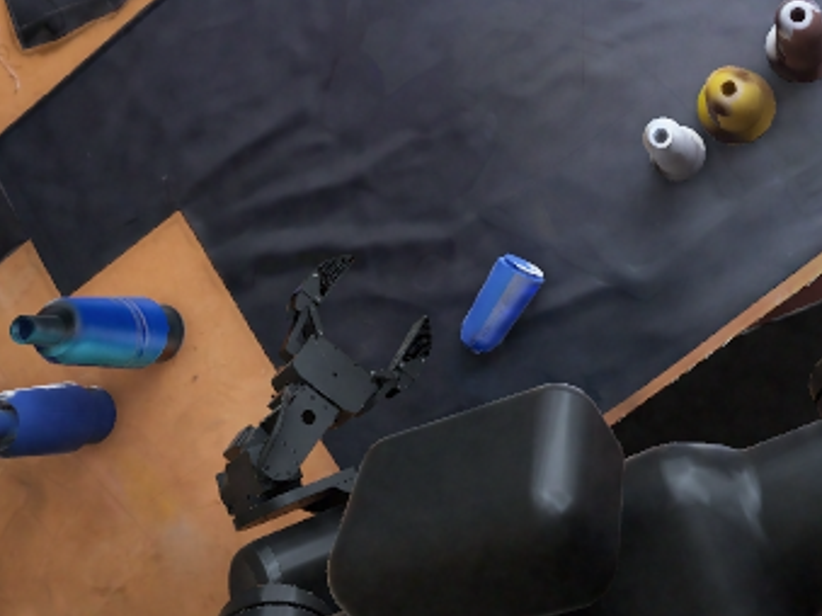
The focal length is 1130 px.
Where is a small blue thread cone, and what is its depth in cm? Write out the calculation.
Location: (481, 318)
Edge pixels: (475, 352), (525, 260)
Span in pixels = √((525 − 475)² + (352 − 260)²) = 105 px
Real span ≈ 11.2 cm
Depth = focal length × real span / span in pixels = 1130 × 11.2 / 105 = 120.5 cm
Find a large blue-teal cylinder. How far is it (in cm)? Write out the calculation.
Location: (117, 331)
Edge pixels: (98, 295), (98, 366)
Span in pixels = 366 − 295 = 71 px
Real span ≈ 7.4 cm
Depth = focal length × real span / span in pixels = 1130 × 7.4 / 71 = 117.8 cm
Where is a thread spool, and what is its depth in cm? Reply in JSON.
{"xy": [680, 158], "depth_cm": 115.4}
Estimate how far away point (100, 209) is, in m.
1.39
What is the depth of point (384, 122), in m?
1.32
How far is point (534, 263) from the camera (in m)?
1.25
